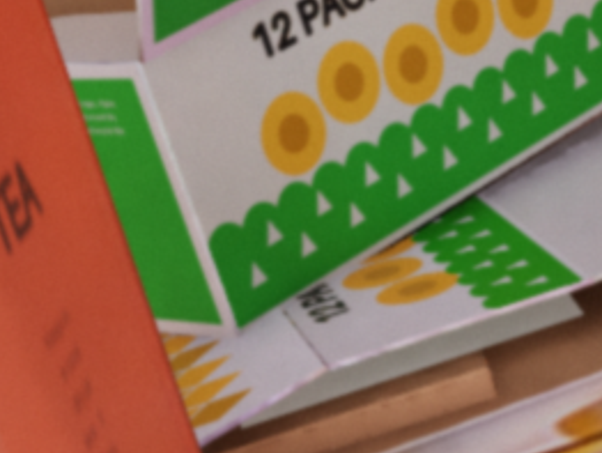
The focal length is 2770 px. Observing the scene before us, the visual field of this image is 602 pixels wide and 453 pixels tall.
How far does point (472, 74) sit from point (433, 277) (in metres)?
0.120

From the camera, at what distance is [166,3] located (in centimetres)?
107.3

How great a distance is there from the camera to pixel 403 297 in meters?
1.091

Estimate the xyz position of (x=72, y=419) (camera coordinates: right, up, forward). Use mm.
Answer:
(-61, -52, 745)

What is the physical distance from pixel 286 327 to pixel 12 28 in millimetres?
343

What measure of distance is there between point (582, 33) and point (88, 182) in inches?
18.54

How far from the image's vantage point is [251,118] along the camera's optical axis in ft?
3.654

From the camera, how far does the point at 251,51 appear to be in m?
1.113

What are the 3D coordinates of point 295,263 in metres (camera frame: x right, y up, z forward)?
(-0.002, -0.015, 1.131)

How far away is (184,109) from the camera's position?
109.3 centimetres

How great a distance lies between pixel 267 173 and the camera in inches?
44.10

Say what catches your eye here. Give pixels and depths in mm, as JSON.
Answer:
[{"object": "brown carton", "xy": [375, 412], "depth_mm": 1066}]

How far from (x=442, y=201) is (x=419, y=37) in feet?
0.230

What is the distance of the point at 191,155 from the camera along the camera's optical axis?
3.594 ft

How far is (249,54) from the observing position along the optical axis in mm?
1112
